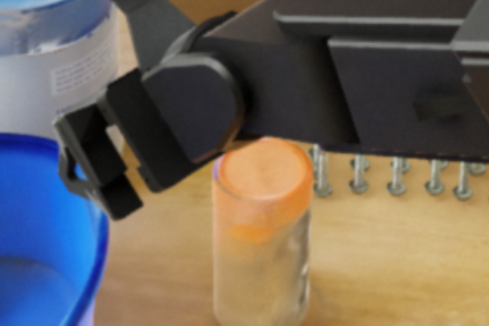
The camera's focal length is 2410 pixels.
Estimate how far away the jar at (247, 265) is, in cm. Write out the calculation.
True size ≈ 6.0 cm
Endpoints: (213, 265), (310, 265)
Size in pixels = 310 - 213 = 97 px
Depth = focal length × true size / size in pixels = 2410 × 6.0 / 97 = 149.1 cm
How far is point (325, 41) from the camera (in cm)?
120.0
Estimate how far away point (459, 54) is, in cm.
108.5
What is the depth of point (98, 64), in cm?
158.9
